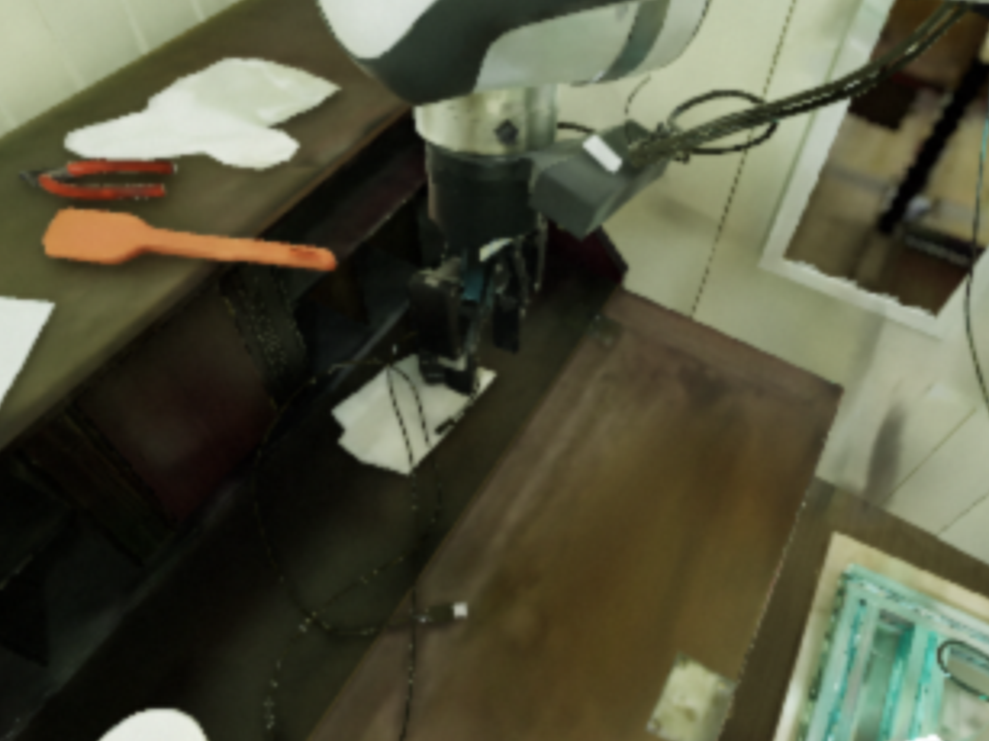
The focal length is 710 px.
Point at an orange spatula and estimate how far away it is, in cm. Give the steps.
Pixel: (75, 230)
Endpoints: (48, 231), (334, 263)
Span in pixels = √((334 - 48)² + (263 - 231)²) = 288 px
True span ≈ 23.3 cm
Depth = focal length × true span / span in pixels = 710 × 23.3 / 288 = 57.4 cm
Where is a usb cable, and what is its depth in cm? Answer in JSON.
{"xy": [446, 610], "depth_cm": 70.6}
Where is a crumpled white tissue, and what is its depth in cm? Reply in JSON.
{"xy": [256, 98], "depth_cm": 70.6}
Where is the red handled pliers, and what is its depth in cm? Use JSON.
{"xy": [37, 178], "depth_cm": 62.2}
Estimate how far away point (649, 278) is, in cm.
158.9
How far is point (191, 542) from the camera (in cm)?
72.5
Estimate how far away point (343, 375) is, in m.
0.857
